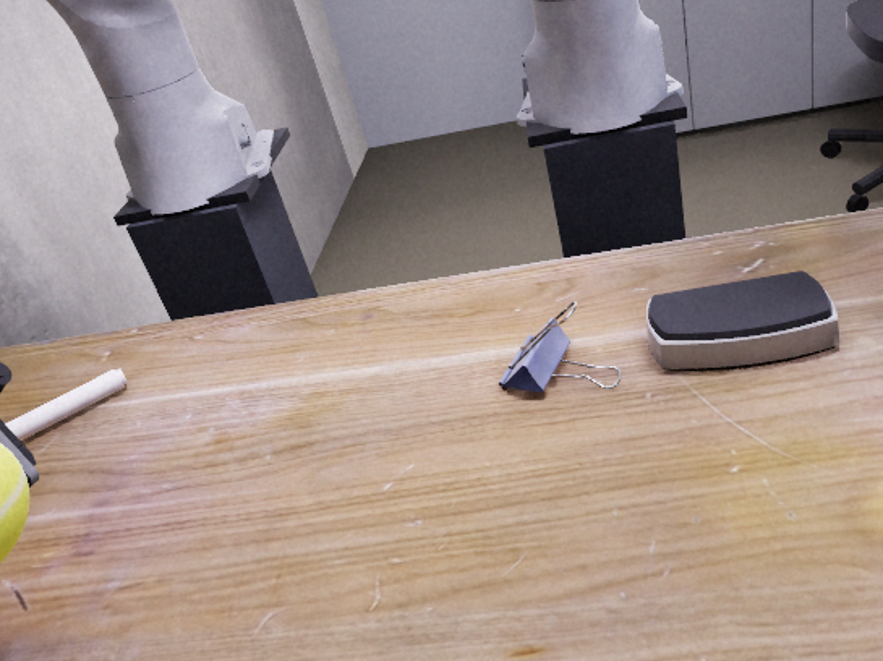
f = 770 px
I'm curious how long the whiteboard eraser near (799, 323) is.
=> 11.2 centimeters
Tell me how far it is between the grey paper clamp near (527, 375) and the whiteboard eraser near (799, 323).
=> 17.0 centimeters
